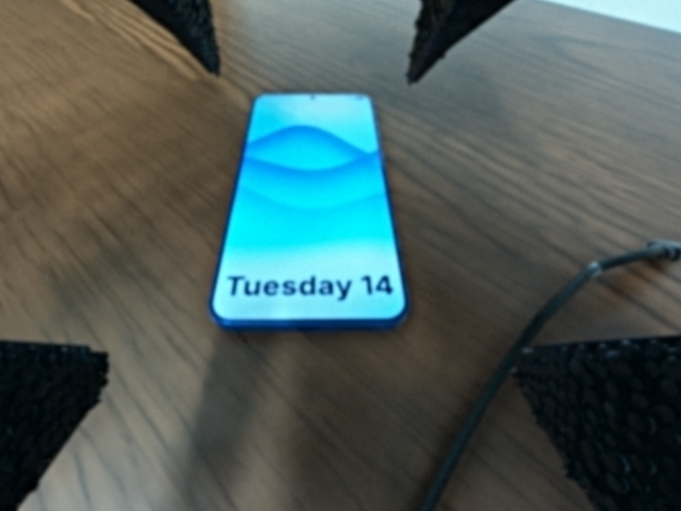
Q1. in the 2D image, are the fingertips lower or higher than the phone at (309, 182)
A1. Lower

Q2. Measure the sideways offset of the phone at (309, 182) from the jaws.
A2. Left: 0.2 inches

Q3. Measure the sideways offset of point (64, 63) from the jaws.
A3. Left: 7.8 inches

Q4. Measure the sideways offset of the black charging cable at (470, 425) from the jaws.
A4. Right: 1.7 inches

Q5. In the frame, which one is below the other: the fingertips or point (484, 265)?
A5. The fingertips

